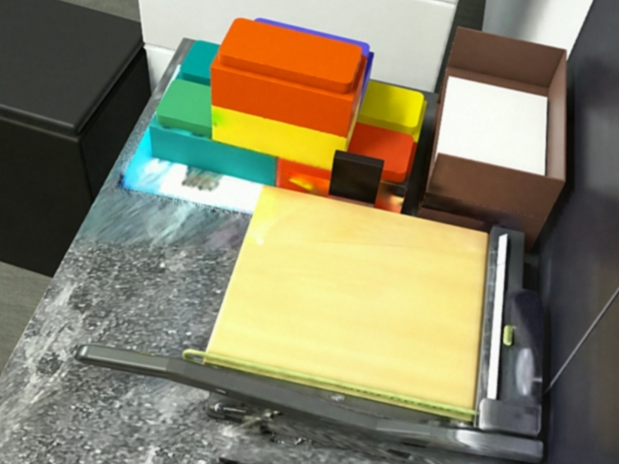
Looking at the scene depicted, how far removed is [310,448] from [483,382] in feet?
0.69

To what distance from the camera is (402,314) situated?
0.93 m

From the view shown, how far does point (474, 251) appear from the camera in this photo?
99.6 cm

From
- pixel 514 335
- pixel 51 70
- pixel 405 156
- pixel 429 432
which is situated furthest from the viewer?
pixel 51 70

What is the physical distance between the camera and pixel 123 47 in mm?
1698

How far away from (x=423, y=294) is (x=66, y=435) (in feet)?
1.47

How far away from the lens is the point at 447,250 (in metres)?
0.99

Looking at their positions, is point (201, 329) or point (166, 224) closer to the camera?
point (201, 329)

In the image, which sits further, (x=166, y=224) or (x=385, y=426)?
(x=166, y=224)

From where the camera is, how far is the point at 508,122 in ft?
3.60

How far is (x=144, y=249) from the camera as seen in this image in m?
1.02

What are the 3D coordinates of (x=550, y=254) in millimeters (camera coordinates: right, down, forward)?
(324, 30, 1005)

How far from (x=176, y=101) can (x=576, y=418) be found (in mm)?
672

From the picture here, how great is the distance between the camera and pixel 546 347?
0.92m

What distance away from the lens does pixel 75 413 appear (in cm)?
87.2

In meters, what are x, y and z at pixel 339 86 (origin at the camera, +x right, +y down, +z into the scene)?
(0.038, -0.179, 0.941)

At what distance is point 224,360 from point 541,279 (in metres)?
0.45
